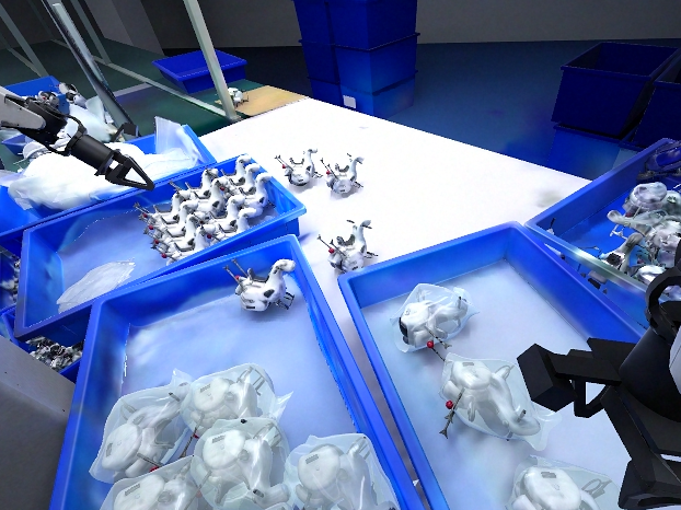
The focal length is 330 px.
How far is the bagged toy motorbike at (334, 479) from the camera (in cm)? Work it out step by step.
Real size ≈ 12.3 cm
Edges: (287, 479), (389, 479)
Apparent size = 389 - 287 = 102 px
Distance = focal length * real size / apparent size = 330 * 12.3 / 102 = 39.8 cm
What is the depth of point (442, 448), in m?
0.455
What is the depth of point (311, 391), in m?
0.528
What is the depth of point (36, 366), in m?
0.509
